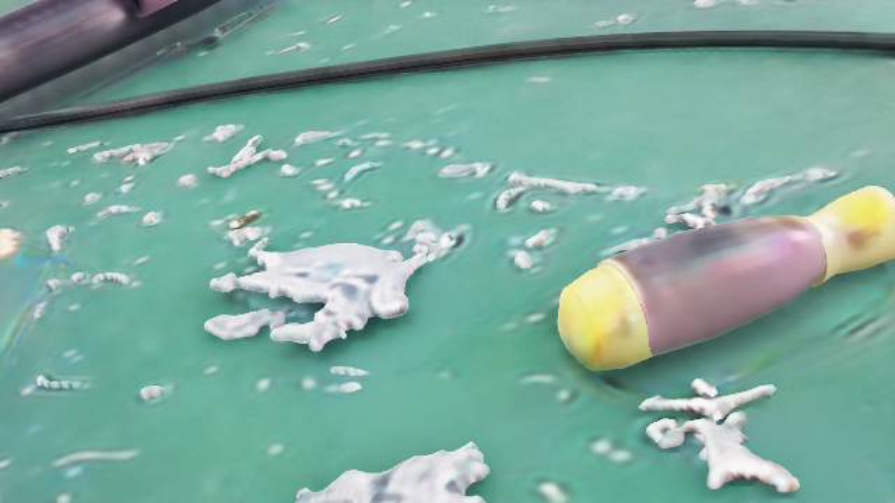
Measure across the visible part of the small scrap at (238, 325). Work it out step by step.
Actual size ≈ 2.4 cm
Edges: (205, 330), (285, 319)
Apparent size = √((285 − 205)² + (330 − 319)²) = 81 px
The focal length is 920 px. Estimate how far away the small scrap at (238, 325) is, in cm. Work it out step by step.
Depth = focal length × actual size ÷ apparent size = 920 × 2.4 ÷ 81 = 27.3 cm
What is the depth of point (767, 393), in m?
0.22
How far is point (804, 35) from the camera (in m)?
0.35
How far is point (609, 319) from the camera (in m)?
0.22
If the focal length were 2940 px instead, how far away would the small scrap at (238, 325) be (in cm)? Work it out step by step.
Depth = focal length × actual size ÷ apparent size = 2940 × 2.4 ÷ 81 = 87.1 cm
